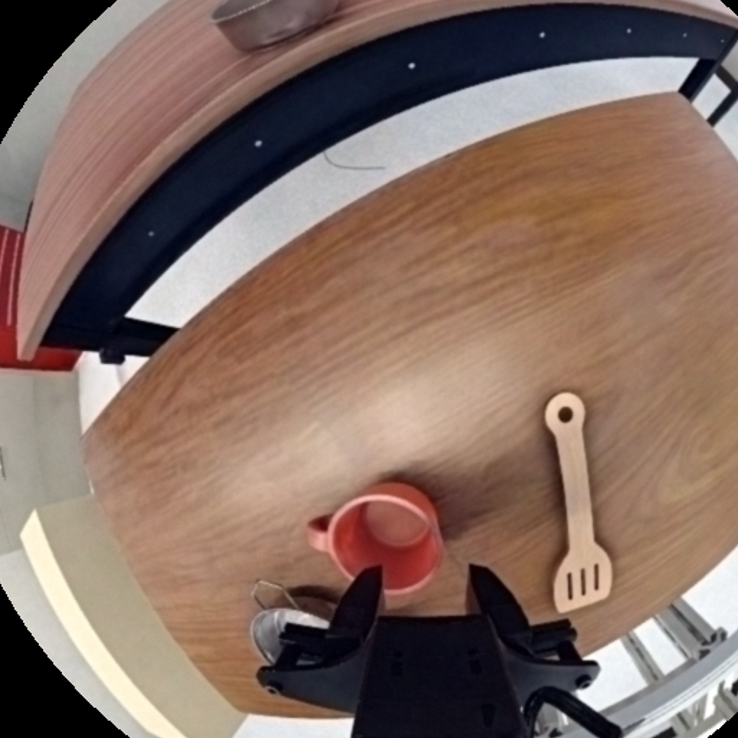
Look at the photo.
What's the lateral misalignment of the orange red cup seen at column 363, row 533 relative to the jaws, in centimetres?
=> That's 3.7 centimetres to the left.
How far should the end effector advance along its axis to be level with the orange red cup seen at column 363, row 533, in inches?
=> The orange red cup seen at column 363, row 533 is 2.4 inches ahead.
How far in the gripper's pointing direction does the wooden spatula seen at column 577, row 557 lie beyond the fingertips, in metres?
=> Close to 0.047 metres.
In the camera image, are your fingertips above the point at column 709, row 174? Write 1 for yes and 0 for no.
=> 0.
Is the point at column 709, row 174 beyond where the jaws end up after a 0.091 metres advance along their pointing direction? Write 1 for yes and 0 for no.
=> 0
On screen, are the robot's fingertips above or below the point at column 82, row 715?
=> In the picture, the robot's fingertips are above the point at column 82, row 715.
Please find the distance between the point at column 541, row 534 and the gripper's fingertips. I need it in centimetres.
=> Something like 9.4 centimetres.
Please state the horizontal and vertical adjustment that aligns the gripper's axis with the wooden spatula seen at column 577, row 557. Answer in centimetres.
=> The sideways and vertical offset from the gripper's axis to the wooden spatula seen at column 577, row 557 is 9.7 centimetres to the right and 2.0 centimetres down.
